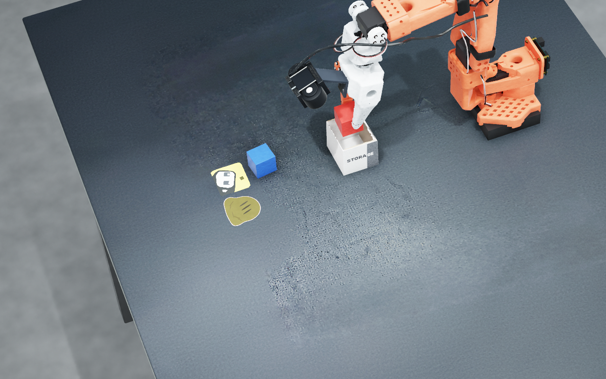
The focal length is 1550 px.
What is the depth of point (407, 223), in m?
2.030
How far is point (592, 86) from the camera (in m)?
2.163
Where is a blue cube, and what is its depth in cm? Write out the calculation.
Location: (266, 163)
Edges: (255, 147), (267, 174)
Apparent span = √((267 - 255)² + (174 - 147)²) = 30 px
True span ≈ 4.0 cm
Distance = focal length × true span / apparent span = 1550 × 4.0 / 30 = 206.7 cm
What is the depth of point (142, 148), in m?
2.146
